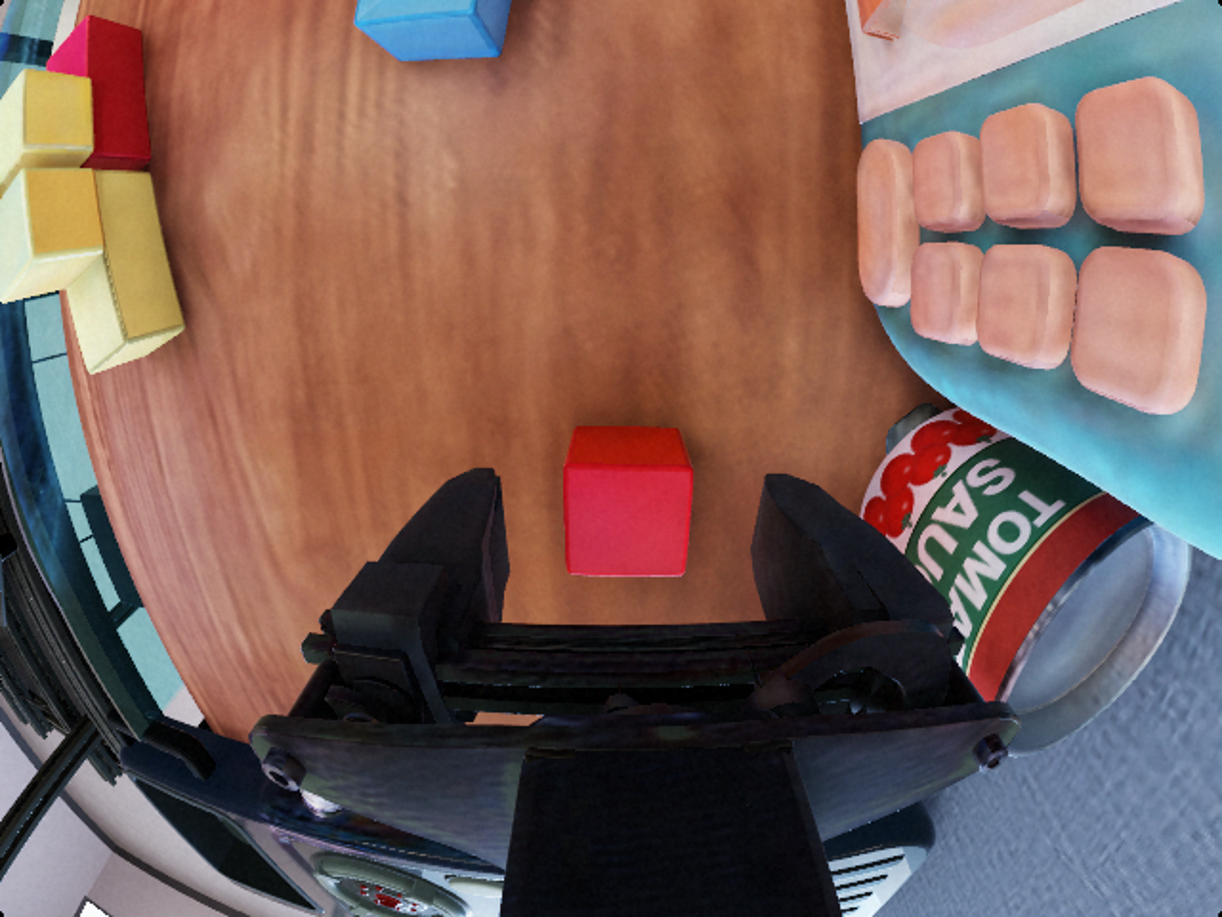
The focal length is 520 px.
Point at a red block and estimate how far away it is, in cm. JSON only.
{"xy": [615, 516], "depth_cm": 11.9}
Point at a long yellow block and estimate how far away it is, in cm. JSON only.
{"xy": [146, 314], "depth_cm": 11.2}
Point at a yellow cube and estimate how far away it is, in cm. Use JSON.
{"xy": [65, 239], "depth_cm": 7.6}
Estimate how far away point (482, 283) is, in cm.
12.8
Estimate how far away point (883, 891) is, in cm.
18.9
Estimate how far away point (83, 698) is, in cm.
20.7
